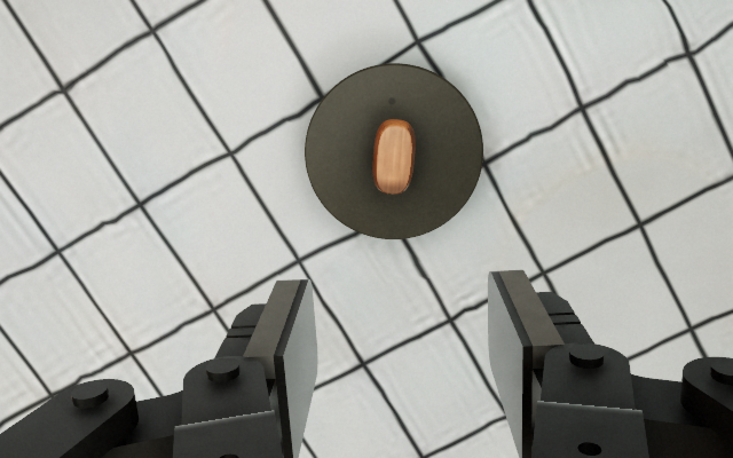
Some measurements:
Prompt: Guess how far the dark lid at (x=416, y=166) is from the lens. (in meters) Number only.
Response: 0.247

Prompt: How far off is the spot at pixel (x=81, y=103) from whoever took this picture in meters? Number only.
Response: 0.256

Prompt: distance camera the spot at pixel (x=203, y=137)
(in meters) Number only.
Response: 0.259

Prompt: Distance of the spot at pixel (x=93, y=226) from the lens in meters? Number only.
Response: 0.270

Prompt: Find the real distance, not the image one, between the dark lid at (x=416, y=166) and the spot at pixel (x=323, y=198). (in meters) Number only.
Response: 0.033

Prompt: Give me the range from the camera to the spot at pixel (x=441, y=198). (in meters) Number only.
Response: 0.251

